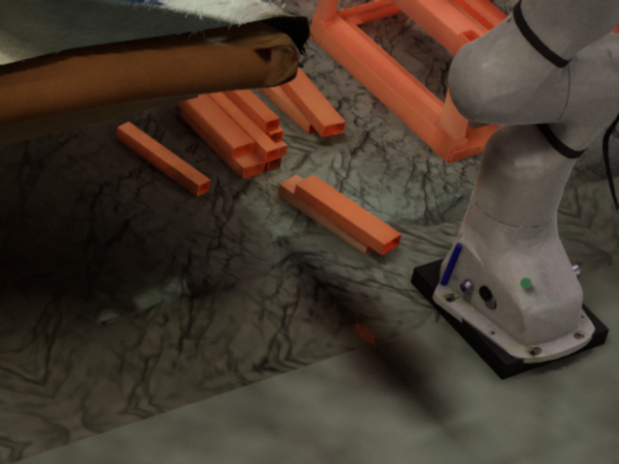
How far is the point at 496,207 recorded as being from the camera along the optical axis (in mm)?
2903

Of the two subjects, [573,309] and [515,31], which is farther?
[573,309]

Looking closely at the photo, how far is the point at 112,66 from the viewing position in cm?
265.1

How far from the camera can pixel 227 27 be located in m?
2.74

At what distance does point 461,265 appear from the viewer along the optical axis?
9.739 ft

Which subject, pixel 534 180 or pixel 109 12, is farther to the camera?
pixel 534 180

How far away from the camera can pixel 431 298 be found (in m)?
3.01

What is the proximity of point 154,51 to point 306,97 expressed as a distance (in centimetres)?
60.5

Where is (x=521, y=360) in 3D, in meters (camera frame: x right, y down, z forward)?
(0.267, 0.161, 2.922)

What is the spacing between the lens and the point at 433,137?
3272 mm

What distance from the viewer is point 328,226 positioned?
3.10 metres

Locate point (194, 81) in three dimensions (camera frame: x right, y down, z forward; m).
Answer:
(-0.133, -0.174, 2.690)

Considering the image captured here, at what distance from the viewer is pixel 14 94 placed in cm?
259.1

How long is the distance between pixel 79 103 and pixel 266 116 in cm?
57.8

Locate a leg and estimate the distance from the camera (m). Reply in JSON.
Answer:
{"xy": [193, 183], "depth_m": 3.102}

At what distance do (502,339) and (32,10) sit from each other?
738 millimetres

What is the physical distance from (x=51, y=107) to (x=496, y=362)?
0.68 metres
